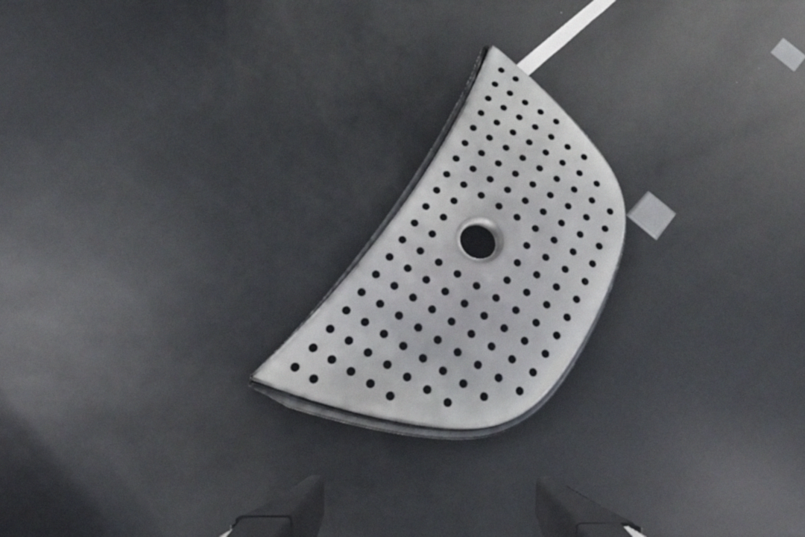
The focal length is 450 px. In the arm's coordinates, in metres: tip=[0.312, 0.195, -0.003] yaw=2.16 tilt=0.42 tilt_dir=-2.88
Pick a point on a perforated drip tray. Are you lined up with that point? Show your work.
Perforated drip tray: pixel (510, 247)
Spot straight below the gripper: (403, 462)
Offset right in the picture ≈ 0.040 m
Offset up in the picture ≈ 0.086 m
Picture right, in the arm's axes = (cos(yaw), sin(yaw)) = (cos(2.16), sin(2.16)) = (-0.556, 0.831)
Picture up, in the arm's axes = (-sin(yaw), cos(yaw)) = (-0.831, -0.556)
Move = offset right × picture right + offset up × picture up = 0.040 × (-0.556, 0.831) + 0.086 × (-0.831, -0.556) = (-0.094, -0.015) m
New position = tip + move = (0.312, 0.195) + (-0.094, -0.015) = (0.218, 0.180) m
Length of the move = √((-0.094)² + (-0.015)²) = 0.095 m
Lined up (within 0.02 m)? 0.095 ≥ 0.02, so no
